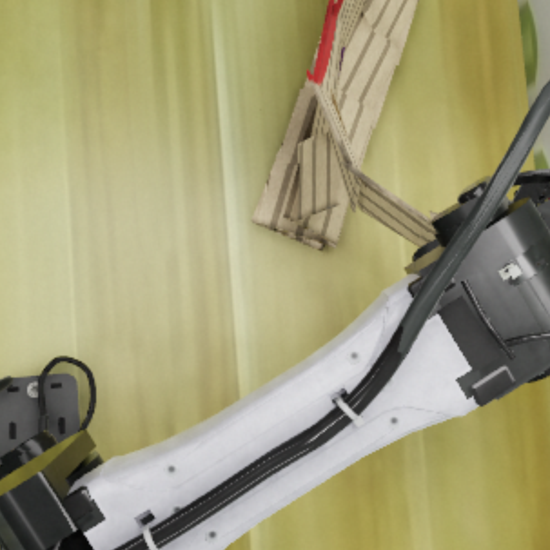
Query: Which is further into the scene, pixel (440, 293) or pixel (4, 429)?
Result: Pixel (4, 429).
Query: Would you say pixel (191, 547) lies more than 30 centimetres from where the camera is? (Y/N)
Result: Y.
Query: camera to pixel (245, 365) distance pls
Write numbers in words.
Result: Ninety-four centimetres.
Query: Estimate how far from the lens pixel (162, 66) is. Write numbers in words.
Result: Ninety-five centimetres.
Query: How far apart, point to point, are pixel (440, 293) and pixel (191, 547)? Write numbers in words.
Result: Fifteen centimetres.
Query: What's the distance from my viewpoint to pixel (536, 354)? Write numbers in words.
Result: Forty-three centimetres.
